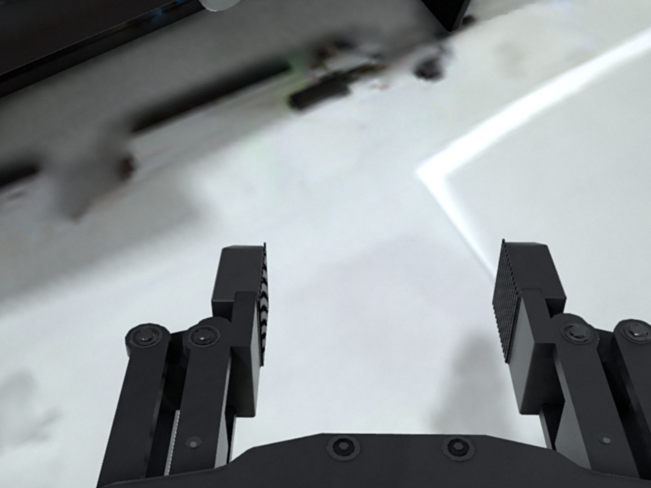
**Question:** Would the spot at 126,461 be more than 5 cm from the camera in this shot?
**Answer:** yes

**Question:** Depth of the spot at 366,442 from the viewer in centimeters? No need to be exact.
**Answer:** about 13 cm

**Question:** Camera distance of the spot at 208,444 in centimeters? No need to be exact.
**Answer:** about 13 cm

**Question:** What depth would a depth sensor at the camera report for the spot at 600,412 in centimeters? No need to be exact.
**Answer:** about 14 cm

